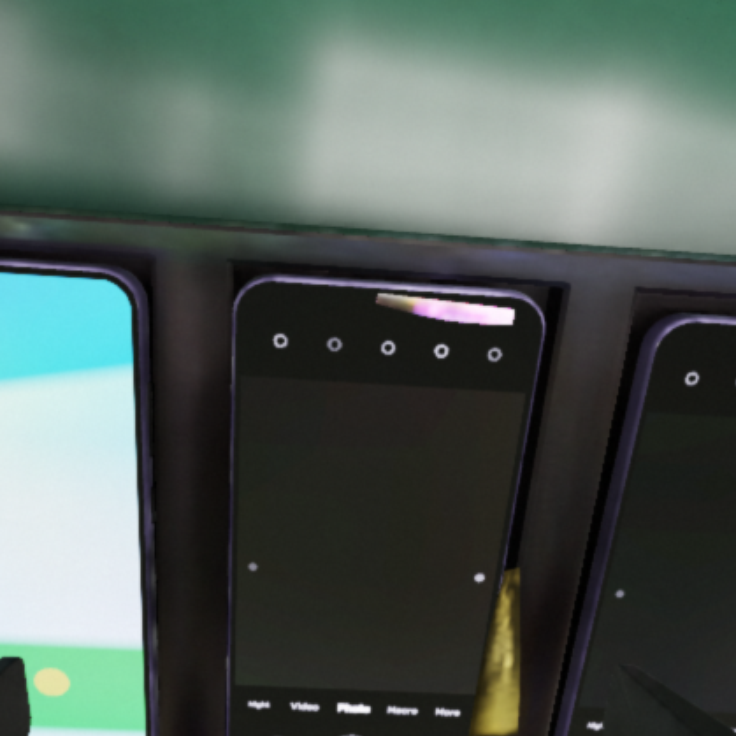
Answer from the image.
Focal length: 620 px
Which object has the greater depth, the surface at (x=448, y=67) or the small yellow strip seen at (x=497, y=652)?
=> It's the small yellow strip seen at (x=497, y=652).
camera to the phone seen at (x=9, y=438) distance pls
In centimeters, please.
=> It's roughly 15.3 cm from the lens.
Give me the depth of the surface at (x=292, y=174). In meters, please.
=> About 0.157 m.
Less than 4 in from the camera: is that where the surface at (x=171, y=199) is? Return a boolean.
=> False
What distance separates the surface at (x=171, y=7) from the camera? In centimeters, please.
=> About 14.4 cm from the camera.
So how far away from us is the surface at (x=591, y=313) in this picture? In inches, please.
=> Looks like 6.0 in.
